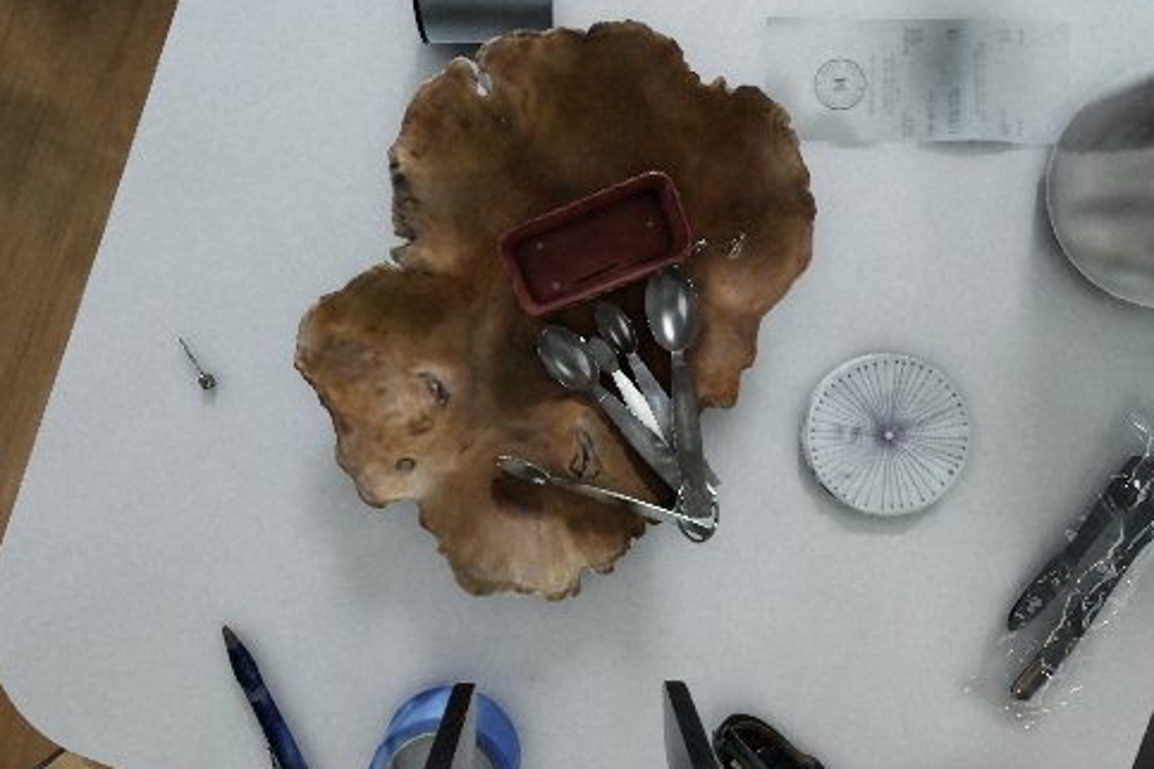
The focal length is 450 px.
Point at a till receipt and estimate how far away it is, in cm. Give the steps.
Pixel: (928, 65)
Endpoints: (765, 79), (1067, 82)
Size in pixels = √((1067 - 765)² + (82 - 79)²) = 302 px
Real size ≈ 19.5 cm
Distance = focal length × real size / size in pixels = 450 × 19.5 / 302 = 29.1 cm
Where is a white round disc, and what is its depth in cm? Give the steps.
Pixel: (873, 464)
Endpoints: (800, 434), (970, 434)
Size in pixels = 970 - 800 = 170 px
Real size ≈ 10.6 cm
Distance = focal length × real size / size in pixels = 450 × 10.6 / 170 = 28.1 cm
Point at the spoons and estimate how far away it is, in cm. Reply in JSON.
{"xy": [672, 440], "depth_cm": 24.8}
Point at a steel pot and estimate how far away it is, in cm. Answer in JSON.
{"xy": [1152, 220], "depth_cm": 23.5}
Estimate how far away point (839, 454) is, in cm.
28.3
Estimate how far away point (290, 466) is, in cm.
29.6
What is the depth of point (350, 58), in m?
0.29
